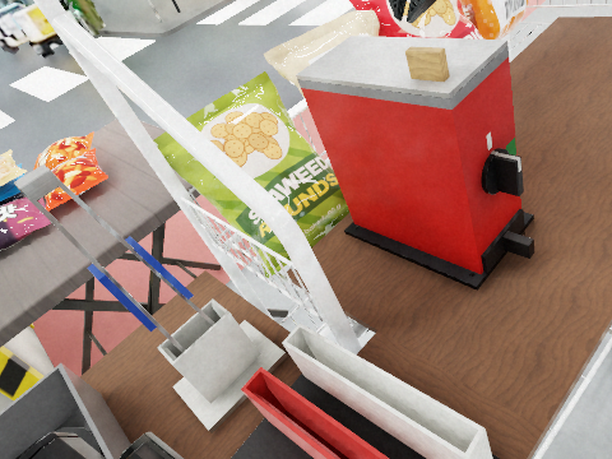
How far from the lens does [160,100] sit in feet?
1.31

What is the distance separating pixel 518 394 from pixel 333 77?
0.942 ft

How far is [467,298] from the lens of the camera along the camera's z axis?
40.8 cm

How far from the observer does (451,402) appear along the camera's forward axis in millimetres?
346

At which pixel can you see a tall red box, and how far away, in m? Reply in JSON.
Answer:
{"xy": [423, 112], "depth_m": 0.331}

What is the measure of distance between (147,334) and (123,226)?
669 mm

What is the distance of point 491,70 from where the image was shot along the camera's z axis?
327 mm

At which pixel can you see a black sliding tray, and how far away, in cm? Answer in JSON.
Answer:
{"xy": [502, 241], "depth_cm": 41.3}

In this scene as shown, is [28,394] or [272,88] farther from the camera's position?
[272,88]

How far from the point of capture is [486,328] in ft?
1.25

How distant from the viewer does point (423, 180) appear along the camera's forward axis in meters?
0.38

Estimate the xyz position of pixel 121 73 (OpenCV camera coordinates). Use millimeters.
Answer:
(-155, -132, 411)

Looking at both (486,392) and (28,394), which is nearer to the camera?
(486,392)

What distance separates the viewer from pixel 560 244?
1.355 ft

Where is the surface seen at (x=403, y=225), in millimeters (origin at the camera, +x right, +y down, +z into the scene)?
(97, -4, 454)

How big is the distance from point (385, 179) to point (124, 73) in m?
0.24

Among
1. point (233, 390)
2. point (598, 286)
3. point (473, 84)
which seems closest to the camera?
point (473, 84)

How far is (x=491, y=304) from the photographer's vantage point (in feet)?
1.29

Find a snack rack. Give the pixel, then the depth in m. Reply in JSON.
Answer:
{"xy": [92, 58], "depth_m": 0.422}

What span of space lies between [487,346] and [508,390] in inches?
1.61
